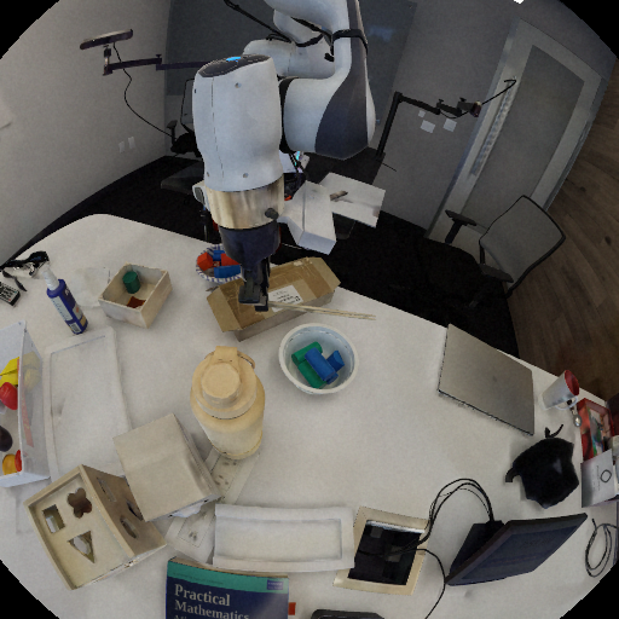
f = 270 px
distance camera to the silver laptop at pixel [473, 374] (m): 0.600
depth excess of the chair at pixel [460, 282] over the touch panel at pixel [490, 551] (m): 1.087
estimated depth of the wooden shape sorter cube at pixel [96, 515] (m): 0.200
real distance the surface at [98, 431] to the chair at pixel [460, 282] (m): 1.577
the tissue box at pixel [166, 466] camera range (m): 0.289
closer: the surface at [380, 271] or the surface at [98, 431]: surface at [98, 431]
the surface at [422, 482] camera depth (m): 0.429
